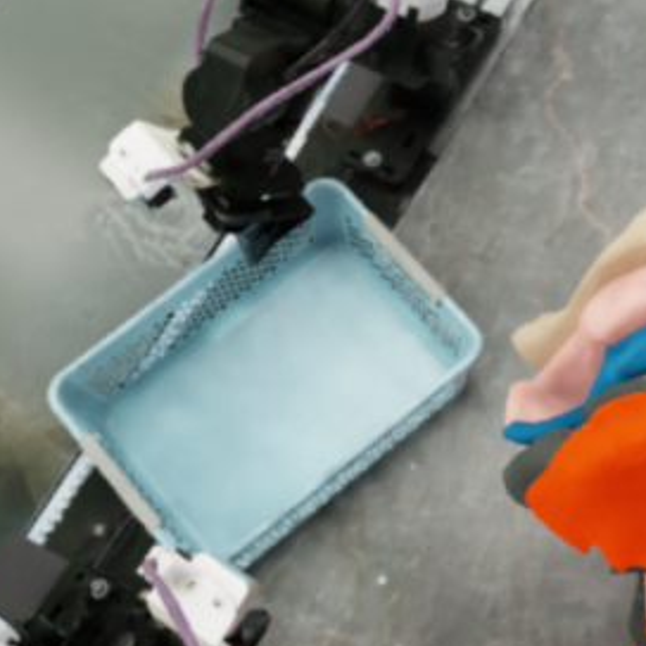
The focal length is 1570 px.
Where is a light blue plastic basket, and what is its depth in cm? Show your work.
Position in the image: (328, 359)
Edge pixels: (121, 496), (412, 257)
Apparent size = sqrt((412 - 121)**2 + (496 - 257)**2) = 377 px
Actual size ~ 30.2 cm
Distance from the camera = focal length * actual size / apparent size = 1570 * 30.2 / 377 = 125.8 cm
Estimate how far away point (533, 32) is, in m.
1.490
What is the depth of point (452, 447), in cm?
133.2
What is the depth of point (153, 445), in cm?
134.1
